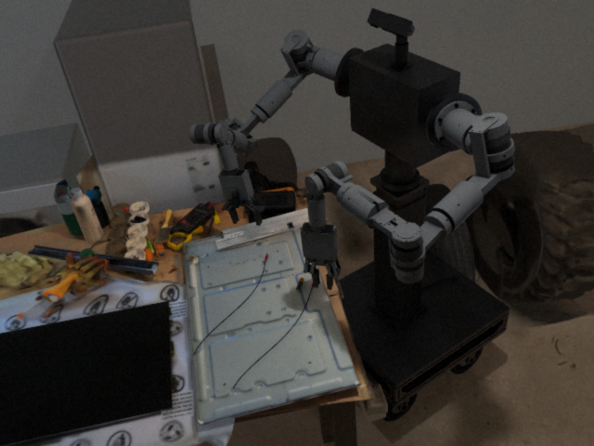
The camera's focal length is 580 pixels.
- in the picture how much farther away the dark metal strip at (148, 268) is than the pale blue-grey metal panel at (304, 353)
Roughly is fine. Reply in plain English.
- The dark metal strip at (148, 268) is farther by 0.3 m.
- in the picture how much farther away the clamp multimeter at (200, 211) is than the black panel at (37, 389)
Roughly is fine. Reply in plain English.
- The clamp multimeter at (200, 211) is farther by 0.6 m.
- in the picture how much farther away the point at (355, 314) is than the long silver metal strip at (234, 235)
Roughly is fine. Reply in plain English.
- The point at (355, 314) is farther by 0.4 m.
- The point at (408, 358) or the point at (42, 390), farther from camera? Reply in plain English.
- The point at (408, 358) is the more distant one.
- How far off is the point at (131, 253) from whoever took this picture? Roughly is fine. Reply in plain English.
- Its depth is about 2.0 m.
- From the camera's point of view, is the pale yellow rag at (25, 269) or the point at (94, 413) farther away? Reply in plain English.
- The pale yellow rag at (25, 269).
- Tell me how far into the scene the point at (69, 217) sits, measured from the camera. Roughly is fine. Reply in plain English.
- Its depth is about 2.1 m.
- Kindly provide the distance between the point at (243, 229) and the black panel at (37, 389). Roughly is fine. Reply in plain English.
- I get 0.8 m.
